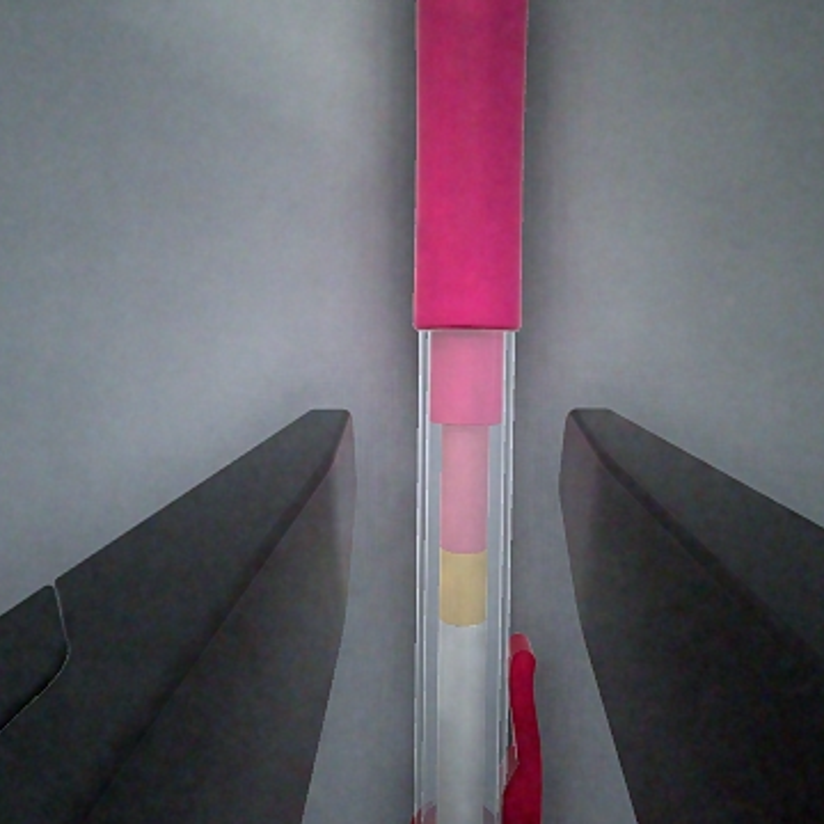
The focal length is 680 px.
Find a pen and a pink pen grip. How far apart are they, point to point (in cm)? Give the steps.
Pen: pixel (447, 786), depth ~ 7.3 cm
Pink pen grip: pixel (474, 46), depth ~ 6.7 cm
Difference in the image plane ~ 7.6 cm
Depth difference = 7.3 - 6.7 = 0.6 cm
Straight-line distance = sqrt(difference in the image plane**2 + depth difference**2) = sqrt(7.6**2 + 0.6**2) = 7.6 cm
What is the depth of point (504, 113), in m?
0.069
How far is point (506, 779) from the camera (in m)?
0.076
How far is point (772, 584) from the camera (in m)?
0.037
